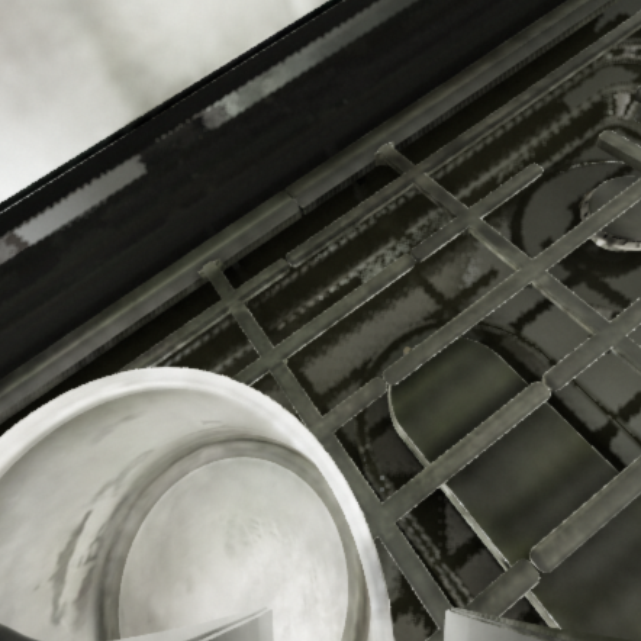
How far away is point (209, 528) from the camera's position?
0.177m

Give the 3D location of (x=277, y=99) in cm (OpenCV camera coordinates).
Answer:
(-2.7, -14.2, 24.8)

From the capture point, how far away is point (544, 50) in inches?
11.40

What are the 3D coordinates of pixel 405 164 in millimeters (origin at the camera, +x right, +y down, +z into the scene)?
(59, -106, 256)

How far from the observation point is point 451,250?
29.1cm

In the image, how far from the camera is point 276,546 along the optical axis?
167mm

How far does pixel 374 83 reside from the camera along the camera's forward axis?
27.6 centimetres

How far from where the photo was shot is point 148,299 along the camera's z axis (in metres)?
0.253

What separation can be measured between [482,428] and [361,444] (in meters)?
0.090

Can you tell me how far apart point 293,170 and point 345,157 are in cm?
4.1

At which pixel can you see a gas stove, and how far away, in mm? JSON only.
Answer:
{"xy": [435, 113], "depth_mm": 275}

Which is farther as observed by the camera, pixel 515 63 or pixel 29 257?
pixel 515 63

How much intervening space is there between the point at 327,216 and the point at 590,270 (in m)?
0.195

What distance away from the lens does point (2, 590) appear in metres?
0.140

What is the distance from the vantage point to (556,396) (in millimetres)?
225

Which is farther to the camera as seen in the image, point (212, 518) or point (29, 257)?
point (29, 257)

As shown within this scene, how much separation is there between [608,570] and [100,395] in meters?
0.233

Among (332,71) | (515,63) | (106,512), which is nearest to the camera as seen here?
(106,512)
